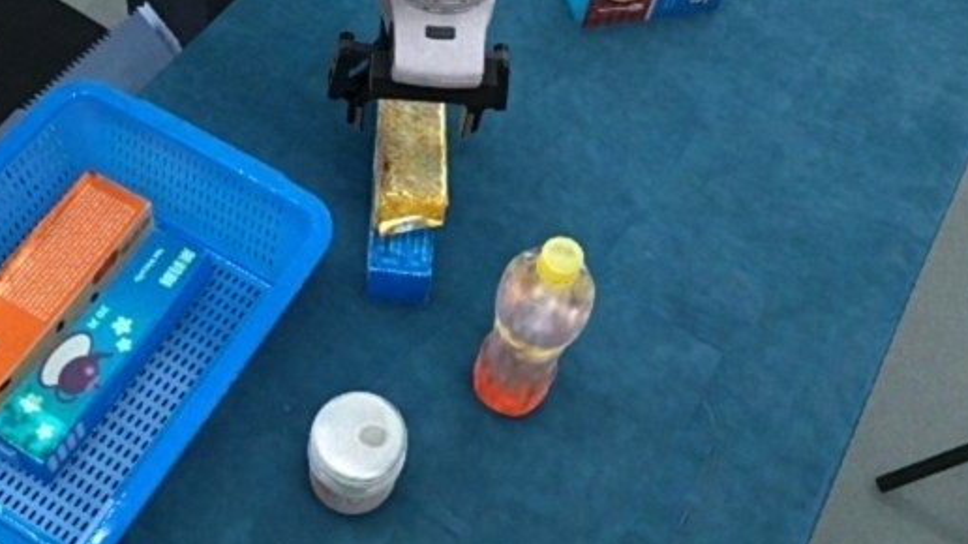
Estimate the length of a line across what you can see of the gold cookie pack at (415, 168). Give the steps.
True size ~ 6.2 cm
Endpoints: (375, 167), (446, 169)
Size in pixels = sqrt((446 - 375)**2 + (169 - 167)**2) = 71 px
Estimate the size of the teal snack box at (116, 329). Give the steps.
True size ~ 21.6 cm
Endpoints: (10, 463), (189, 239)
Size in pixels = sqrt((189 - 10)**2 + (463 - 239)**2) = 287 px
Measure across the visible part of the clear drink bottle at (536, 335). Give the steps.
True size ~ 5.5 cm
Endpoints: (495, 317), (564, 348)
Size in pixels = sqrt((564 - 495)**2 + (348 - 317)**2) = 76 px
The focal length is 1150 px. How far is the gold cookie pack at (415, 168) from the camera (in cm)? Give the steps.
Distance = focal length * true size / size in pixels = 1150 * 6.2 / 71 = 100.4 cm
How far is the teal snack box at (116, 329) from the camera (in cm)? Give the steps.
Distance = focal length * true size / size in pixels = 1150 * 21.6 / 287 = 86.6 cm
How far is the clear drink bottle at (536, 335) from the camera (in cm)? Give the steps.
Distance = focal length * true size / size in pixels = 1150 * 5.5 / 76 = 83.2 cm
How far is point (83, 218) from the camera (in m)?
0.948
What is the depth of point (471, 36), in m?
0.809
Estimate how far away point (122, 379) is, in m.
0.898
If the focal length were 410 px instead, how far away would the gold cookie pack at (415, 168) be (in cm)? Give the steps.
Distance = focal length * true size / size in pixels = 410 * 6.2 / 71 = 35.8 cm
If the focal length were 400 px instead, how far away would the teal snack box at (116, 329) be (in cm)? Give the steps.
Distance = focal length * true size / size in pixels = 400 * 21.6 / 287 = 30.1 cm
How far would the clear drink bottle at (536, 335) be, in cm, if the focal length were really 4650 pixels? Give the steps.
Distance = focal length * true size / size in pixels = 4650 * 5.5 / 76 = 336.5 cm
